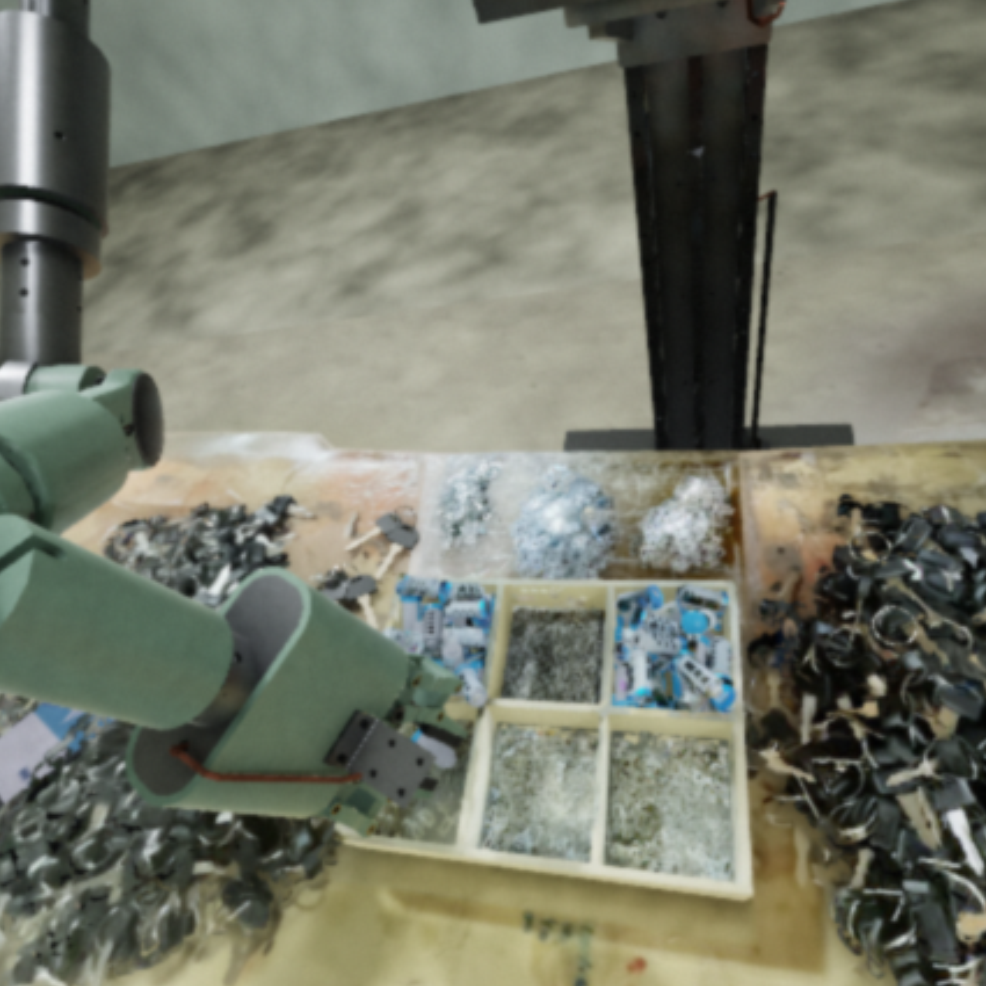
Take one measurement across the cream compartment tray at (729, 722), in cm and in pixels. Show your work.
Actual span ≈ 18.6 cm
Edges: (542, 872), (545, 580)
Span in pixels = √((545 − 542)² + (872 − 580)²) = 292 px
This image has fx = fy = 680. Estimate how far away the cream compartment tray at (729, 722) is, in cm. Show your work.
Depth = focal length × actual span / span in pixels = 680 × 18.6 / 292 = 43.3 cm
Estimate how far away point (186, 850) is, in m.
0.449
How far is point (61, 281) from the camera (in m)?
0.436
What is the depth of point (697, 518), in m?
0.528
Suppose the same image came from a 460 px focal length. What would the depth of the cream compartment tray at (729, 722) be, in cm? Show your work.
Depth = focal length × actual span / span in pixels = 460 × 18.6 / 292 = 29.3 cm
